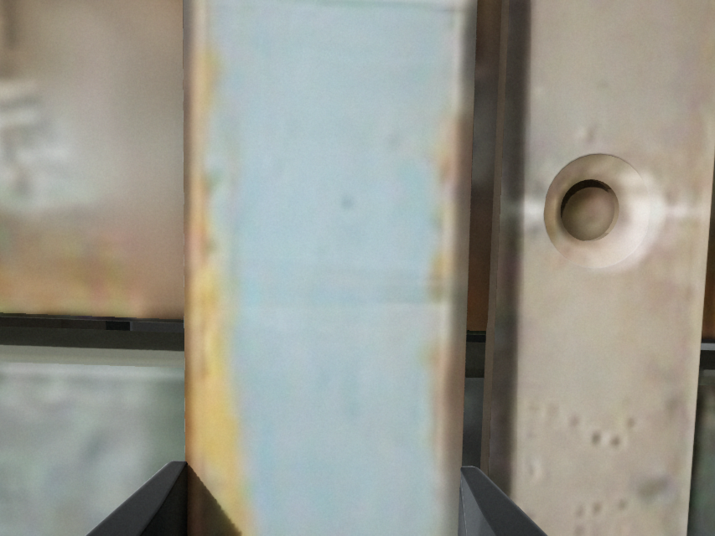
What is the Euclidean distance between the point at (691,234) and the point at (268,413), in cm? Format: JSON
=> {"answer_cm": 9}
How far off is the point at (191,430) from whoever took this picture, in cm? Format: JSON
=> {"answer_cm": 11}
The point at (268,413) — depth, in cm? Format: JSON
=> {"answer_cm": 11}
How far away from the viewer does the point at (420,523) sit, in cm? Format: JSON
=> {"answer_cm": 11}
